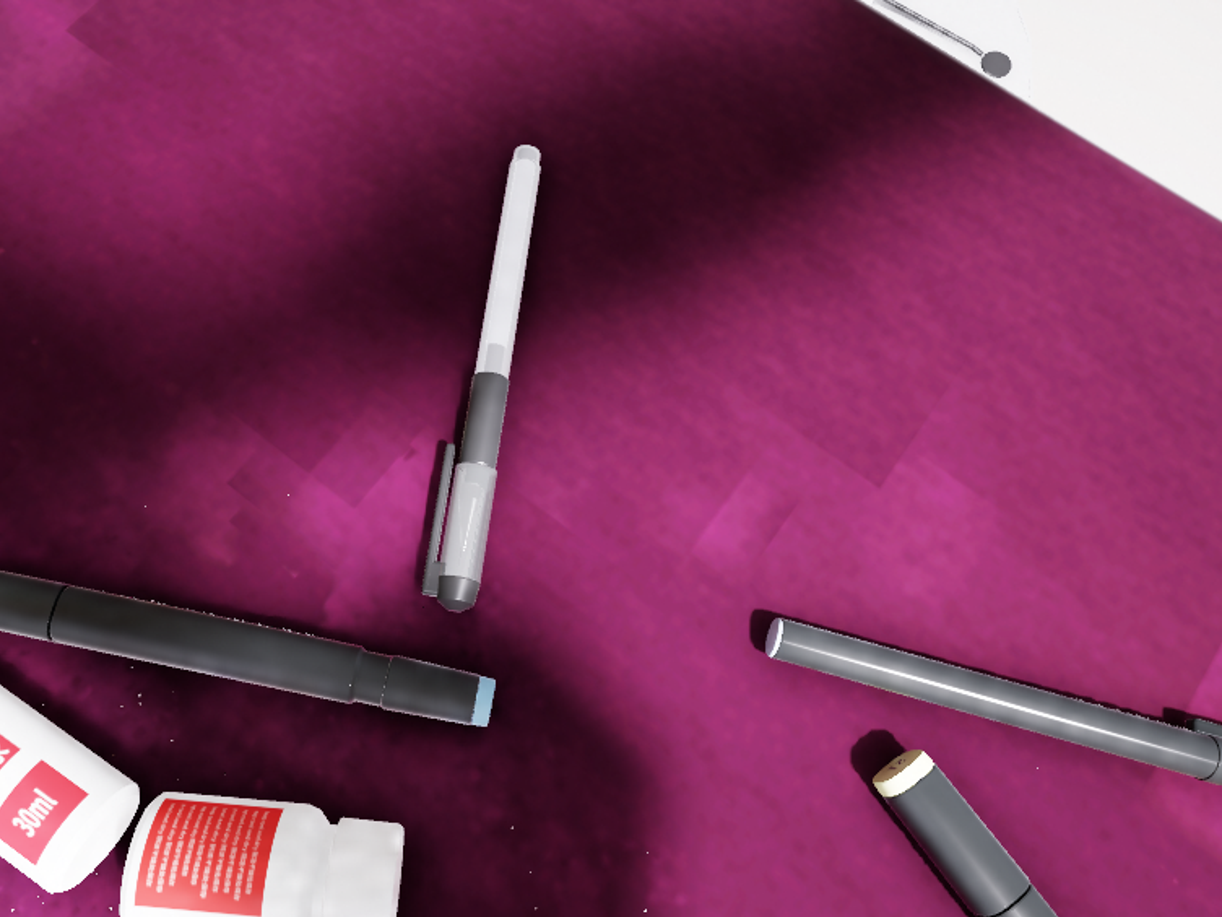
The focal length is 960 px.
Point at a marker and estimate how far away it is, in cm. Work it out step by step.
Position in the image: (931, 821)
Endpoints: (945, 877), (995, 837)
Span in the image = √((995 - 945)² + (877 - 837)²) = 64 px
Actual span ≈ 1.5 cm
Distance = focal length × actual span / span in the image = 960 × 1.5 / 64 = 22.5 cm
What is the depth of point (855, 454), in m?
0.273
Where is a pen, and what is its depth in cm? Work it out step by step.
Position in the image: (1115, 724)
Endpoints: (768, 634), (1218, 761)
Span in the image = √((1218 - 768)² + (761 - 634)²) = 468 px
Actual span ≈ 11.4 cm
Distance = focal length × actual span / span in the image = 960 × 11.4 / 468 = 23.4 cm
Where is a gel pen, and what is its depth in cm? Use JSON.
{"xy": [514, 264], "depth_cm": 27.8}
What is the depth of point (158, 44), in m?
0.310
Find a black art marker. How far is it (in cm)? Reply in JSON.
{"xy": [125, 625], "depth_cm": 23.9}
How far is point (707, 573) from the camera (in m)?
0.262
